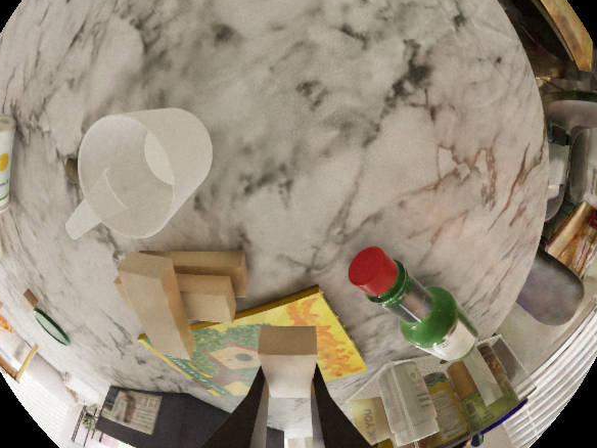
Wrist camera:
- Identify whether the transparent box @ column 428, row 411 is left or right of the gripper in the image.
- The transparent box @ column 428, row 411? right.
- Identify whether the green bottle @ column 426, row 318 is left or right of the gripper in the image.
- The green bottle @ column 426, row 318? right.
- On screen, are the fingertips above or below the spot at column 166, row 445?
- The fingertips appear above the spot at column 166, row 445 in the photo.
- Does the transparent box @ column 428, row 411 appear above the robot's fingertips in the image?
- No.
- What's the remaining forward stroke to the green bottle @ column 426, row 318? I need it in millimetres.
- I'd say 11 mm.
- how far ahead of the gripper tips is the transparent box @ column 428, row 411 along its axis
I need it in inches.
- 0.5 in along the approach axis.
